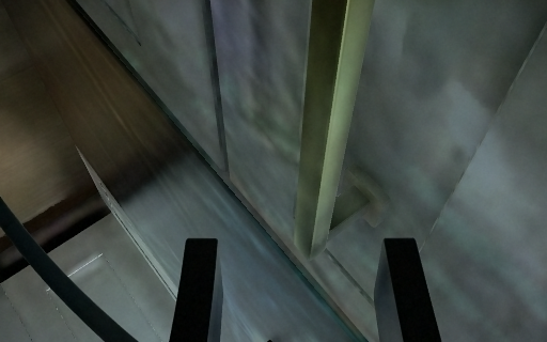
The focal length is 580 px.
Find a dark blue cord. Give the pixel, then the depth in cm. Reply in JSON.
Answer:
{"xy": [116, 333], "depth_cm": 23.1}

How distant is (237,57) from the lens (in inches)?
9.25

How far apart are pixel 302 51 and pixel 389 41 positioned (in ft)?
0.139

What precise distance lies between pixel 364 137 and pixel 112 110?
15.04 inches

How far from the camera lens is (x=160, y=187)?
1.772ft

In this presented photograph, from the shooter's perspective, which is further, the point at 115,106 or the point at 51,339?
the point at 51,339

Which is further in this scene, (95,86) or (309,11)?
(95,86)

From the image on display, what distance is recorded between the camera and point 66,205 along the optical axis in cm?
141.7

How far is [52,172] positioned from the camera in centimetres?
129.8

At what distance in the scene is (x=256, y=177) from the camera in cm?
30.1

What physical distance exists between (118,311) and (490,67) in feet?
3.942

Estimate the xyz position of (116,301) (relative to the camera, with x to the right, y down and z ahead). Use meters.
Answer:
(-0.334, 0.279, 1.233)

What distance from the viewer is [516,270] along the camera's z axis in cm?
15.7

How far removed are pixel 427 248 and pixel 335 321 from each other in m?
0.129

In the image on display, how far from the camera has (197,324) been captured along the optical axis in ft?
0.362

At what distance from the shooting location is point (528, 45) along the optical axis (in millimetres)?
116

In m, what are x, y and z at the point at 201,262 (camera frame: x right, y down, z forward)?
(-0.015, 0.019, 0.123)

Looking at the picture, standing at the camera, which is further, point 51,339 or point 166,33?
point 51,339
